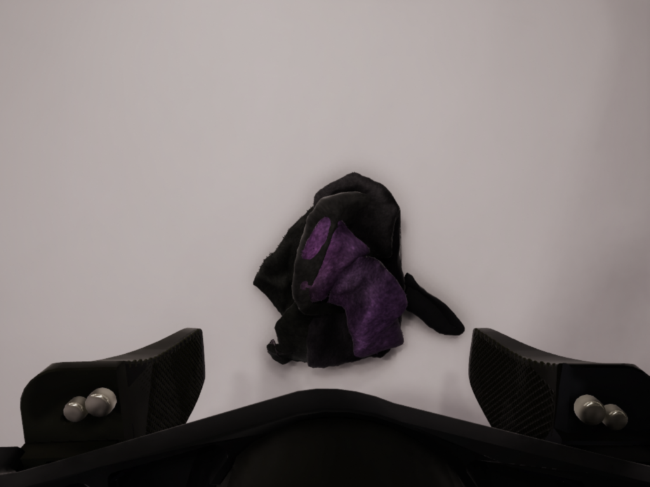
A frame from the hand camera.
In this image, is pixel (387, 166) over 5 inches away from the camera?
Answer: yes
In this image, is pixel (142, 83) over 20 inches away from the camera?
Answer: no
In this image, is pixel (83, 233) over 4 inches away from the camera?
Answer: yes
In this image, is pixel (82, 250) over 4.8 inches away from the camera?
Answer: yes
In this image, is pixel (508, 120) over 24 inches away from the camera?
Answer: no
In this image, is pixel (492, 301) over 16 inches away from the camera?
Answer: no
